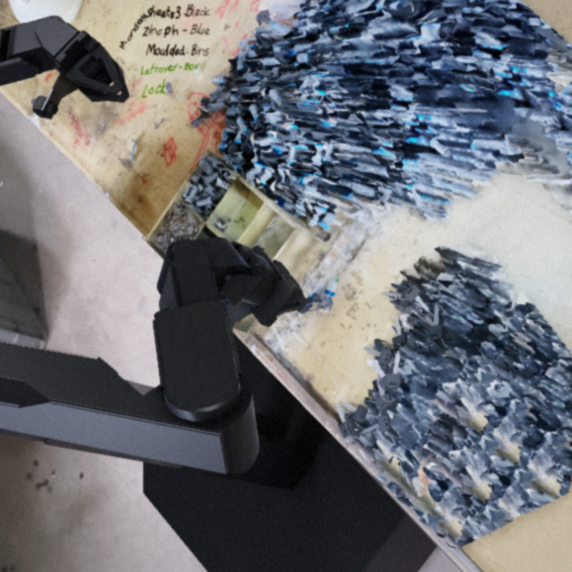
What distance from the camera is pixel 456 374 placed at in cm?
138.7

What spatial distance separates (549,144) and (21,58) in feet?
2.686

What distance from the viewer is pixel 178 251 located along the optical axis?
52.98 inches

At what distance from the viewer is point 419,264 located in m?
1.463

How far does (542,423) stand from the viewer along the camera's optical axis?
1.318 meters

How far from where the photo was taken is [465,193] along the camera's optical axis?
57.82 inches

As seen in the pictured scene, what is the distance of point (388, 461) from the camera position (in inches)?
56.52

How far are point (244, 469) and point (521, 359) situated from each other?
0.384 meters

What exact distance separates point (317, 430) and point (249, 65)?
0.821 meters

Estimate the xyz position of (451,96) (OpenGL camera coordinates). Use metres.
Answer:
(0.221, 0.252, -1.462)

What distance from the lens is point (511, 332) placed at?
136.5 cm

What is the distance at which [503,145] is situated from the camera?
1.441 meters

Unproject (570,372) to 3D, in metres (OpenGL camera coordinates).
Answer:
(0.342, -0.104, -1.314)

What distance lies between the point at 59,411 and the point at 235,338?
4.042 feet

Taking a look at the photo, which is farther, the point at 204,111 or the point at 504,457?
the point at 204,111

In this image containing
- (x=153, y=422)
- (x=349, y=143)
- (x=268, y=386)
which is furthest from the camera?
(x=268, y=386)

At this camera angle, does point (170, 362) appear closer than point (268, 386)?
Yes

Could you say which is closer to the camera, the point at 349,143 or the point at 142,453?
the point at 142,453

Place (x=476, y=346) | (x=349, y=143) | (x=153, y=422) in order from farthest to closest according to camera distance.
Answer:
(x=349, y=143)
(x=476, y=346)
(x=153, y=422)

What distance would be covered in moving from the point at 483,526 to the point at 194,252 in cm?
48.7

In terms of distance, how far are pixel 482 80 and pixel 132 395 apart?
2.120 ft

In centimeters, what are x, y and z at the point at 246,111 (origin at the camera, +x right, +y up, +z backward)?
(-5.9, 26.2, -164.3)

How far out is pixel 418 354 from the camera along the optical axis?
140.7 centimetres
